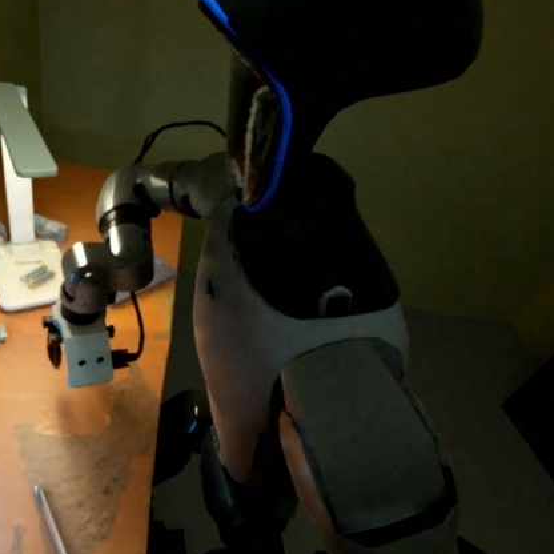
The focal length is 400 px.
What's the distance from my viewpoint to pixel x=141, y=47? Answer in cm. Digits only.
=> 138.1
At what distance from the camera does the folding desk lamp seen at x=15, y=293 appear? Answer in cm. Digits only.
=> 58.6
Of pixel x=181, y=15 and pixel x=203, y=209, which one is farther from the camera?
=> pixel x=181, y=15
